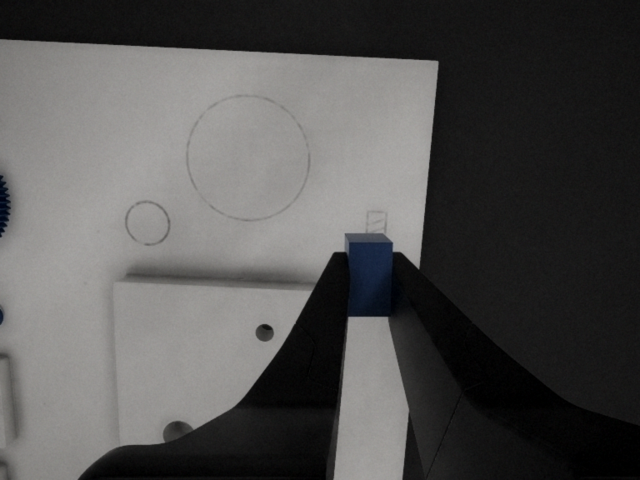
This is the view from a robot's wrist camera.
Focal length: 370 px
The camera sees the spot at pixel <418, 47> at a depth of 18.2 cm.
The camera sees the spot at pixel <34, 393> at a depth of 20.6 cm.
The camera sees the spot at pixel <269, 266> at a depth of 19.4 cm.
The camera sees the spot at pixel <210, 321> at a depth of 18.4 cm.
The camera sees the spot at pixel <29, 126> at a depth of 18.3 cm.
